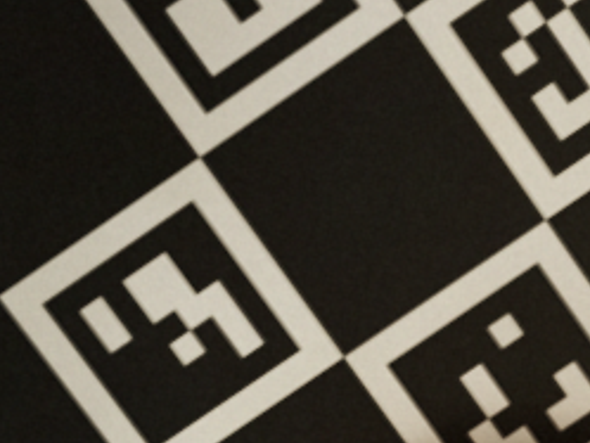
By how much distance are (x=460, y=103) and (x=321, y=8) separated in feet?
0.044

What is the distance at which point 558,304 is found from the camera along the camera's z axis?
0.174 meters

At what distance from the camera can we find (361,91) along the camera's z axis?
0.563 feet

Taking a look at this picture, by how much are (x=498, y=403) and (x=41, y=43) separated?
0.154 feet

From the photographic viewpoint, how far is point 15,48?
0.172 metres

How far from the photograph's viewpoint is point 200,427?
177 mm

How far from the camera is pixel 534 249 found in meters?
0.173

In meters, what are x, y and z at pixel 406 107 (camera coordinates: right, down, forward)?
(0.009, -0.009, 0.172)

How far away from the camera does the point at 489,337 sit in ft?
0.572

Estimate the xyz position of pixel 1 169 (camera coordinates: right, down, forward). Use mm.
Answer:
(-23, -4, 174)

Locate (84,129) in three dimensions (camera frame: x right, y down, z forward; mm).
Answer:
(-17, -7, 173)

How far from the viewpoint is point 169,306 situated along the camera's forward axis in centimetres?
17.5

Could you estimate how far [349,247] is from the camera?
17.4 centimetres

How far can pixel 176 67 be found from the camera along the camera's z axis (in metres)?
0.172
